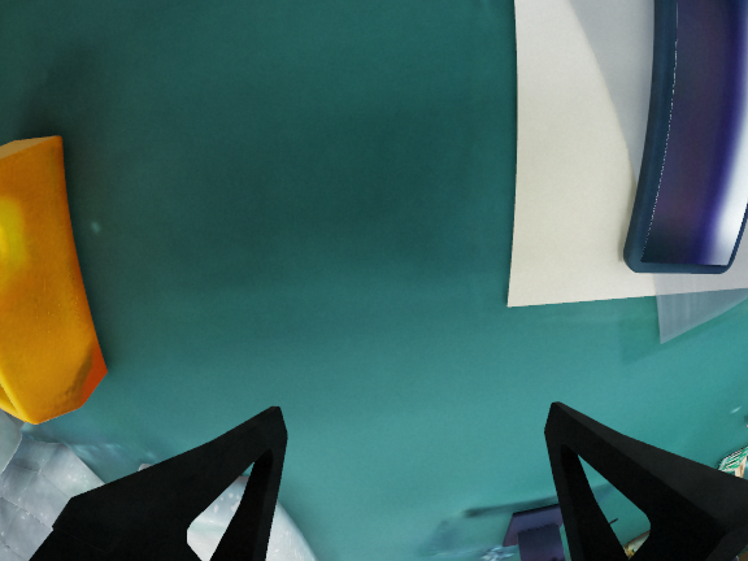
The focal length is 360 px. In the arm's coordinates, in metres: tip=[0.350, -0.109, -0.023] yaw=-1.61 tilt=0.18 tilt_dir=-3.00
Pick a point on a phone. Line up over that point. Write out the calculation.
Phone: pixel (710, 142)
Where the gripper would land: (409, 307)
Gap right in the image ~ 0.134 m
Gap up in the image ~ 0.093 m
Image right, in the arm's axes = (cos(yaw), sin(yaw)) = (cos(-1.61), sin(-1.61)) = (-0.039, -0.999)
Image up, in the arm's axes = (-sin(yaw), cos(yaw)) = (0.999, -0.039)
Move = gap right * image right + gap up * image up = 0.134 * (-0.039, -0.999) + 0.093 * (0.999, -0.039) = (0.088, -0.137) m
Goal = tip + move = (0.350, -0.109) + (0.088, -0.137) = (0.438, -0.246) m
Distance to move = sqrt(0.088**2 + (-0.137)**2) = 0.163 m
Lined up before the move (within 0.02 m)? 0.163 >= 0.02, so no
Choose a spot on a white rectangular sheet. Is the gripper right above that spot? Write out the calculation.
White rectangular sheet: pixel (564, 194)
Where the gripper would land: (409, 307)
Gap right in the image ~ 0.066 m
Gap up in the image ~ 0.057 m
Image right, in the arm's axes = (cos(yaw), sin(yaw)) = (cos(-1.61), sin(-1.61)) = (-0.039, -0.999)
Image up, in the arm's axes = (-sin(yaw), cos(yaw)) = (0.999, -0.039)
Move = gap right * image right + gap up * image up = 0.066 * (-0.039, -0.999) + 0.057 * (0.999, -0.039) = (0.054, -0.068) m
Goal = tip + move = (0.350, -0.109) + (0.054, -0.068) = (0.404, -0.177) m
Distance to move = sqrt(0.054**2 + (-0.068)**2) = 0.087 m
Lined up (within 0.02 m)? 0.087 >= 0.02, so no
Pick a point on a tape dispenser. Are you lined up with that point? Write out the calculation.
Tape dispenser: pixel (27, 285)
Where the gripper would land: (409, 307)
Gap right in the image ~ -0.181 m
Gap up in the image ~ 0.049 m
Image right, in the arm's axes = (cos(yaw), sin(yaw)) = (cos(-1.61), sin(-1.61)) = (-0.039, -0.999)
Image up, in the arm's axes = (-sin(yaw), cos(yaw)) = (0.999, -0.039)
Move = gap right * image right + gap up * image up = -0.181 * (-0.039, -0.999) + 0.049 * (0.999, -0.039) = (0.056, 0.179) m
Goal = tip + move = (0.350, -0.109) + (0.056, 0.179) = (0.406, 0.070) m
Distance to move = sqrt(0.056**2 + 0.179**2) = 0.188 m
Lined up (within 0.02 m)? 0.188 >= 0.02, so no
